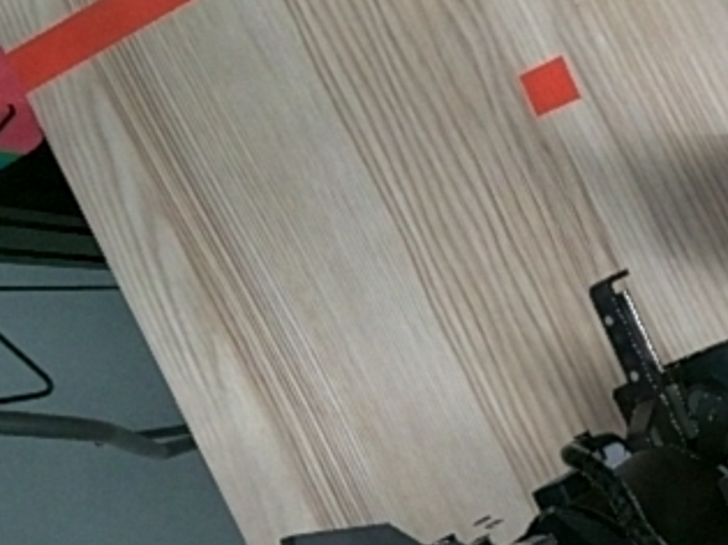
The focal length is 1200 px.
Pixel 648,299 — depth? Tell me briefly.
Pixel 648,299 has a depth from the camera of 47.9 cm.
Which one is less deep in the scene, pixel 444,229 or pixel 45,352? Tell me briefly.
Of pixel 444,229 and pixel 45,352, nearest the camera position is pixel 444,229.
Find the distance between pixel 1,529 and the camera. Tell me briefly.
Pixel 1,529 sits 116.4 cm from the camera.
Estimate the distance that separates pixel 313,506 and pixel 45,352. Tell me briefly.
Pixel 313,506 and pixel 45,352 sit about 67.1 cm from each other.
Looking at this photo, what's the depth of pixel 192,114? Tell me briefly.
Along the camera's viewing axis, pixel 192,114 is 54.7 cm out.
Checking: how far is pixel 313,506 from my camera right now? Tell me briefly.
Measured from the camera, pixel 313,506 is 52.8 cm away.
